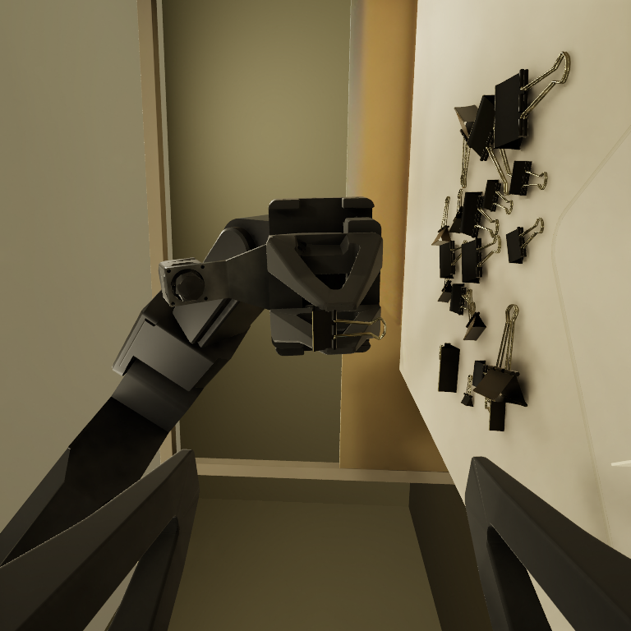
At what distance from the camera does the point at <317, 206> appear? Round it. Use a full sentence.

From where the picture was taken, the point at <317, 206> is about 28 cm away.

Compute the depth of the point at <442, 257> in camera coordinates. Round it. Use a full sentence.

Along the camera's viewing axis, the point at <442, 257> is 55 cm out.

What depth does the camera see the point at <173, 573> at? Round it. Use a full sentence.

From the viewpoint of this photo, the point at <173, 573> is 9 cm away.

